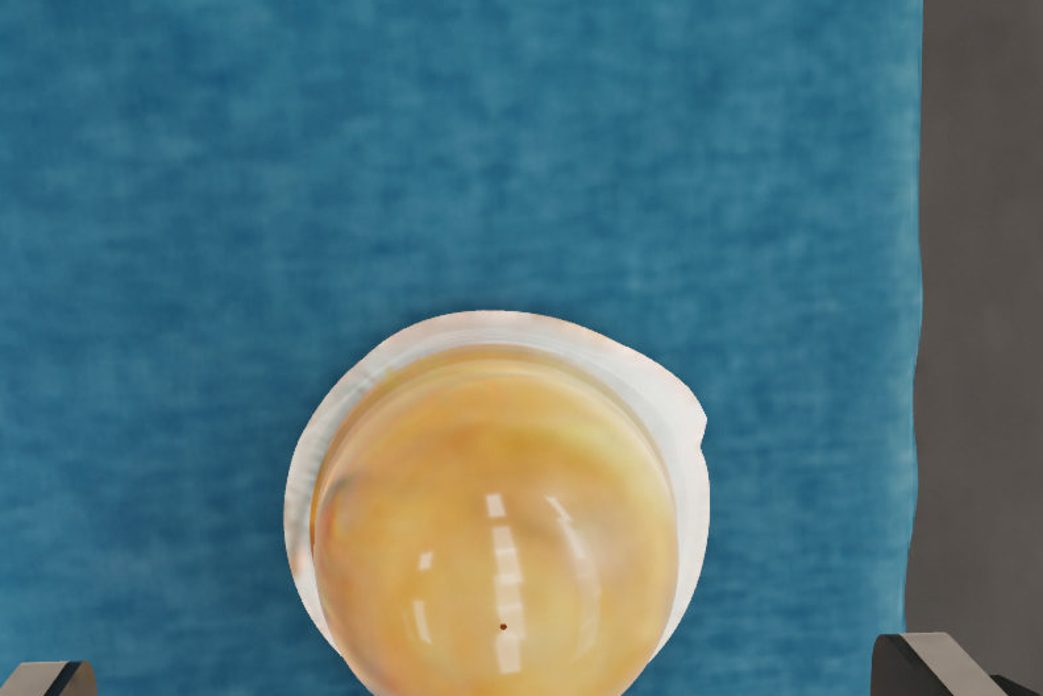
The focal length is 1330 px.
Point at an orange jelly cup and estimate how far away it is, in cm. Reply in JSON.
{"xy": [478, 529], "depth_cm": 22.4}
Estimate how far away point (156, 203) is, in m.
0.267
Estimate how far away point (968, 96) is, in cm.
75.4
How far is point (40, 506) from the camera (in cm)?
28.1
